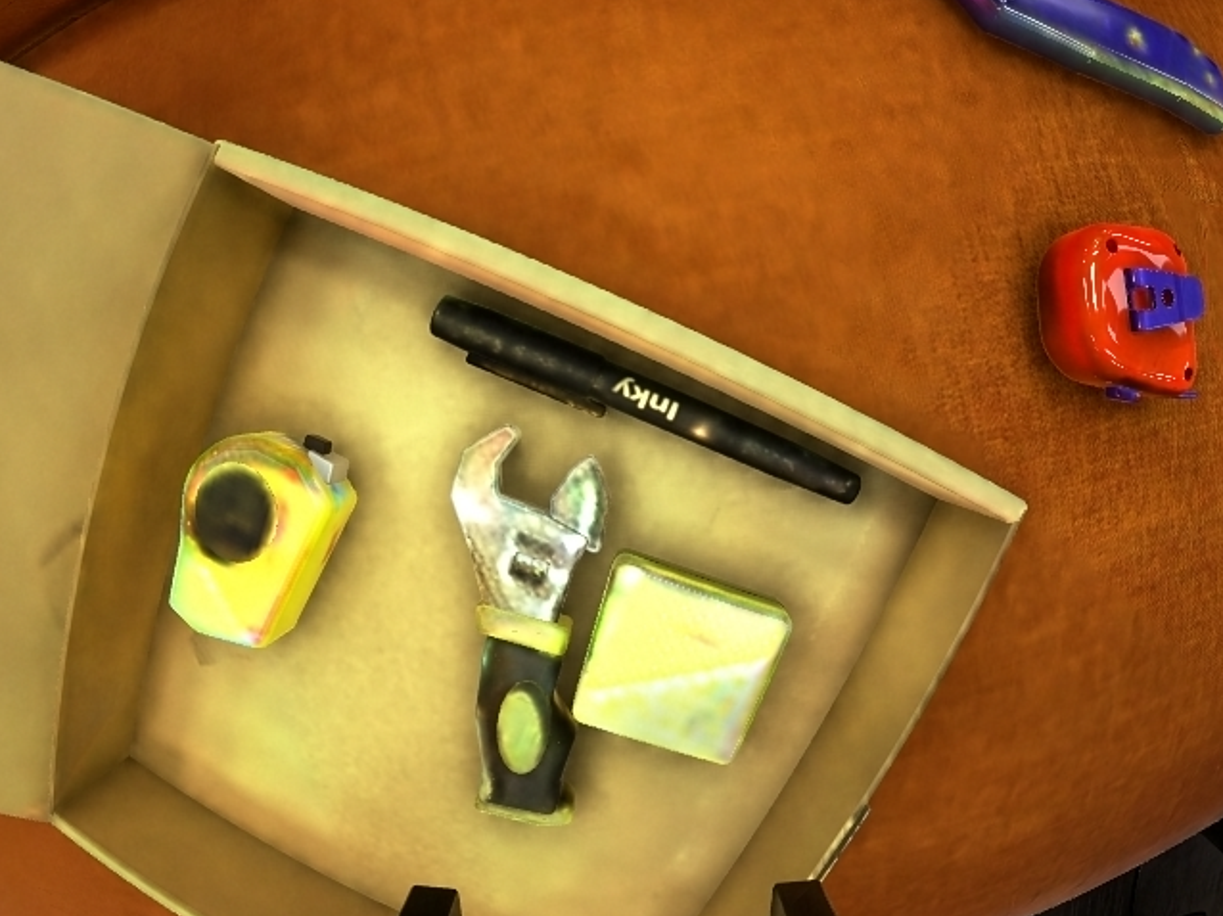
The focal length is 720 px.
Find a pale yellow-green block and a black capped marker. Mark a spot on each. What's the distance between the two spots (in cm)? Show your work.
Pale yellow-green block: pixel (692, 698), depth ≈ 20.0 cm
Black capped marker: pixel (568, 376), depth ≈ 20.1 cm
Gap across the image ≈ 9.9 cm
Depth gap = 20.1 − 20.0 = 0.1 cm
Distance = √(gap across the image² + depth gap²) = √(9.9² + 0.1²) = 9.9 cm
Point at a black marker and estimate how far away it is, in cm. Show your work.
Pixel: (809, 464)
Edges: (596, 378), (858, 491)
Size in the image = √((858 − 596)² + (491 − 378)²) = 285 px
Actual size ≈ 8.4 cm
Distance = focal length × actual size / size in the image = 720 × 8.4 / 285 = 21.2 cm
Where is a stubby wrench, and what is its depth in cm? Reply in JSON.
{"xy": [516, 543], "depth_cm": 20.6}
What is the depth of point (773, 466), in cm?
20.5
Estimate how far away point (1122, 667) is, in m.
0.22
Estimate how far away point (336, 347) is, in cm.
21.6
